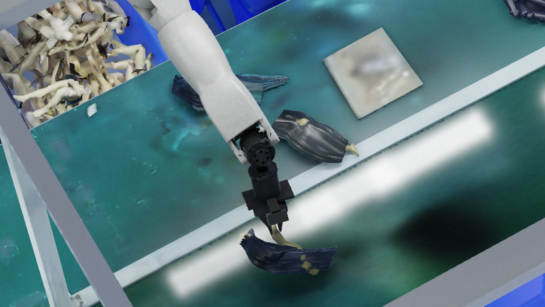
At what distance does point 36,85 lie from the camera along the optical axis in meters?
5.217

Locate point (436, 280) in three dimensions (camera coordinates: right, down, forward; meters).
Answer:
(0.277, 0.214, 3.550)

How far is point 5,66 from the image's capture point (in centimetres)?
517.5

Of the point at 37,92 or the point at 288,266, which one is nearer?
the point at 288,266

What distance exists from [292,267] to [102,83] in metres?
0.879

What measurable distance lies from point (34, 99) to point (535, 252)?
1894 mm

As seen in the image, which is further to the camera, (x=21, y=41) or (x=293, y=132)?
(x=21, y=41)

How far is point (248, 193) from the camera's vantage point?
14.683ft

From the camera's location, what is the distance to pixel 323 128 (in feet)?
15.216

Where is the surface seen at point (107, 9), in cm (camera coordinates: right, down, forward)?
(-40.5, -35.2, 516.7)

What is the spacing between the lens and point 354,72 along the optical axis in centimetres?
474.4

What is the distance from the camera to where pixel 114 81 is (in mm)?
5133

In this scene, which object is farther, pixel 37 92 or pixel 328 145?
pixel 37 92

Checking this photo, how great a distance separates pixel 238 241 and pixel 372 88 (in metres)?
0.488

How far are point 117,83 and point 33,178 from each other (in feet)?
5.032

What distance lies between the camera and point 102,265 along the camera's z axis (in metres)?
3.538

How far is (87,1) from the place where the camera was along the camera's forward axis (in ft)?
17.385
